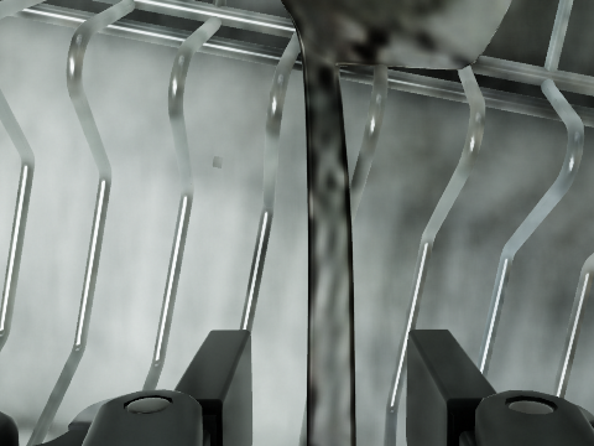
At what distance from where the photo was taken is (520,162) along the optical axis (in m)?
0.216

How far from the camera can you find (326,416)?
182 mm

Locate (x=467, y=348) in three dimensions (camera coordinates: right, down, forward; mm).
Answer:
(56, 42, 224)

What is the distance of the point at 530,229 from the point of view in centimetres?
17.9

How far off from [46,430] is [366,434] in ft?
0.335

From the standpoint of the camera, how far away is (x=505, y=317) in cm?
22.2

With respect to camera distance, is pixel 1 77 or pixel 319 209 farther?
pixel 1 77

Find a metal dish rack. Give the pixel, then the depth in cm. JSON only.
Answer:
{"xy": [186, 10], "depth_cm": 18.9}

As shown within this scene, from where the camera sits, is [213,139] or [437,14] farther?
[213,139]

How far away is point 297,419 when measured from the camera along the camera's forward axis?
22.9 centimetres

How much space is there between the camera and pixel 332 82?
0.174 meters

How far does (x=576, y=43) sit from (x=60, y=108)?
165 millimetres

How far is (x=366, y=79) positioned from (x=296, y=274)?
0.068 meters

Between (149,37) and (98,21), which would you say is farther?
(149,37)

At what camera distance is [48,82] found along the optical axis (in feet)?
0.724

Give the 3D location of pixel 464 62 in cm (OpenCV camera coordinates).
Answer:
(4.3, -4.1, 17.2)

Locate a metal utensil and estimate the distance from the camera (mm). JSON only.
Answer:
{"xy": [326, 37], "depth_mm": 174}

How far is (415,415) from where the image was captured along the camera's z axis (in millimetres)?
111

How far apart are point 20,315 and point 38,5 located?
0.330 ft
